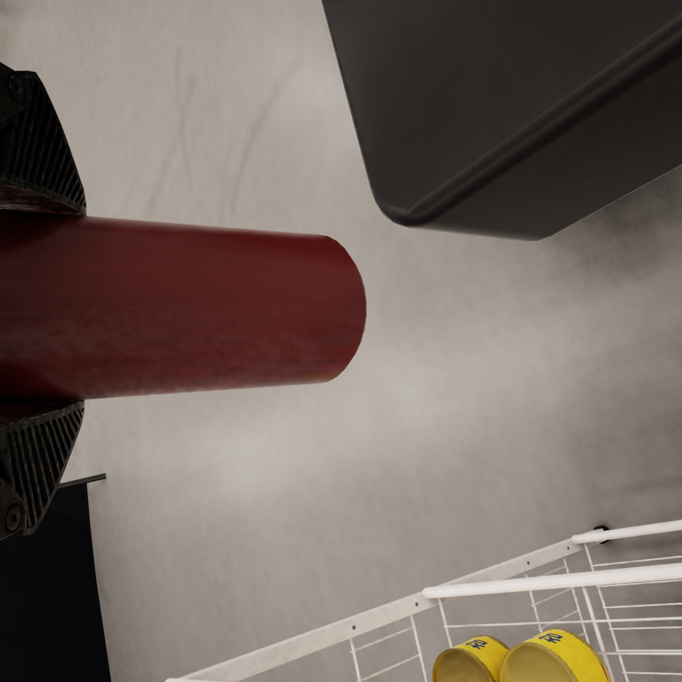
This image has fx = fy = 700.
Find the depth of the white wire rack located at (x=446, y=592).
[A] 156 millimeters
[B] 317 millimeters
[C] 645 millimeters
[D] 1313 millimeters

C

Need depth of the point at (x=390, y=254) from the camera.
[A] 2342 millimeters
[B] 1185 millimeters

B

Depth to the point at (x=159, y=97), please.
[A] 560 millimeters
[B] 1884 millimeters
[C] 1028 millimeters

B

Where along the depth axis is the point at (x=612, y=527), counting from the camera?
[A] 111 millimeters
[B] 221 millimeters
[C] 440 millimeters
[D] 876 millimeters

D

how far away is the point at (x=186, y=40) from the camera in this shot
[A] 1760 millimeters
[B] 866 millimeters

A

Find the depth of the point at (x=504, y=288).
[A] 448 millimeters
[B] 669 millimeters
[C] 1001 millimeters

C

